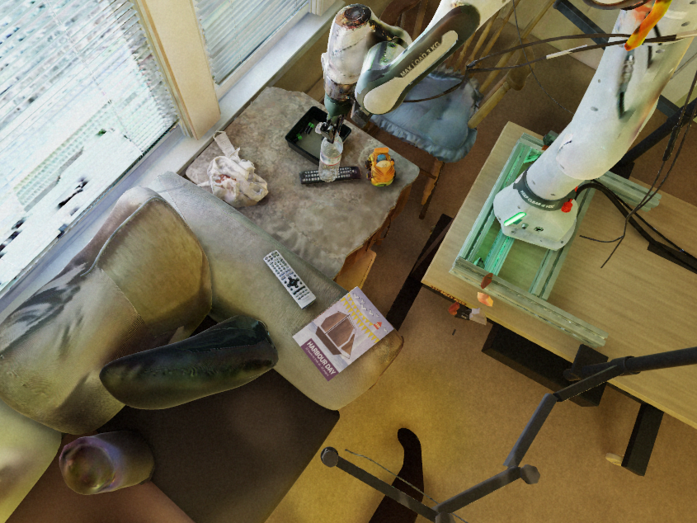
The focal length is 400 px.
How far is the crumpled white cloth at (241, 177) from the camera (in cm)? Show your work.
Actual size ≈ 21.3 cm
Endpoints: (212, 159), (267, 193)
Apparent size = √((267 − 212)² + (193 − 159)²) = 65 px
Depth = focal length × actual size / apparent size = 400 × 21.3 / 65 = 131.1 cm
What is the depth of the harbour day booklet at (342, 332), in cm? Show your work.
Actual size ≈ 23.0 cm
Endpoints: (310, 359), (375, 306)
Apparent size = √((375 − 310)² + (359 − 306)²) = 84 px
Depth = focal length × actual size / apparent size = 400 × 23.0 / 84 = 109.5 cm
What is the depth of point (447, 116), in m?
1.562
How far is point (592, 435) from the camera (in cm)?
167.3
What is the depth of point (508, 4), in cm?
222.7
